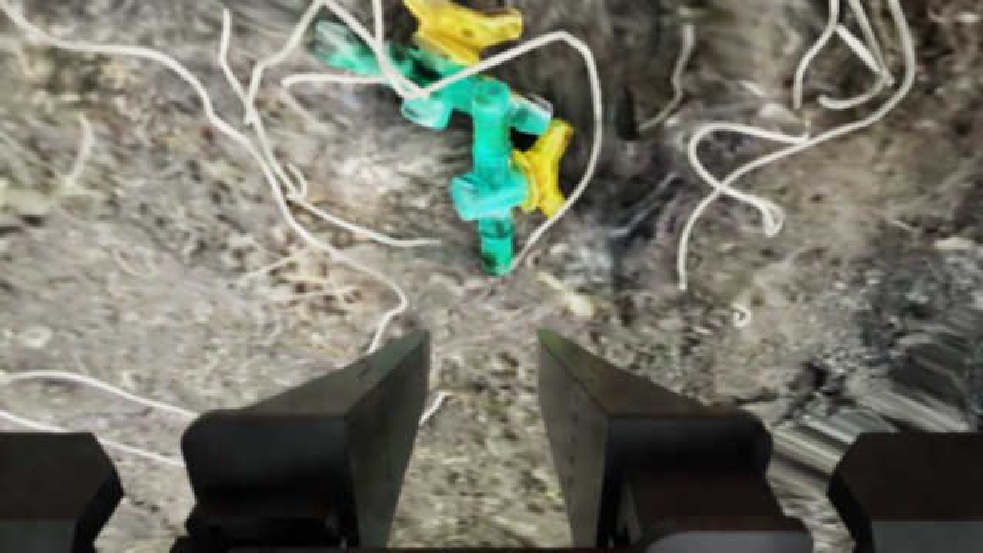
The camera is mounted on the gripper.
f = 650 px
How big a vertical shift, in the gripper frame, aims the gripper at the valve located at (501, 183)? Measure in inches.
0.3 inches up.
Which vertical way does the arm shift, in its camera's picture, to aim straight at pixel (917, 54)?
Up.
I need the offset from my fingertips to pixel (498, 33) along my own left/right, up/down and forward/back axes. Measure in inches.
0.2 inches to the right, 2.7 inches up, 4.7 inches forward.
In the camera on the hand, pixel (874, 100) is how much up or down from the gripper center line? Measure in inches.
1.6 inches up.
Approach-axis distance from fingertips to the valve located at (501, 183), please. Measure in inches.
About 4.3 inches.
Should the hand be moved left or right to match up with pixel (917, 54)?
Right.
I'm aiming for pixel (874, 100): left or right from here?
Right.
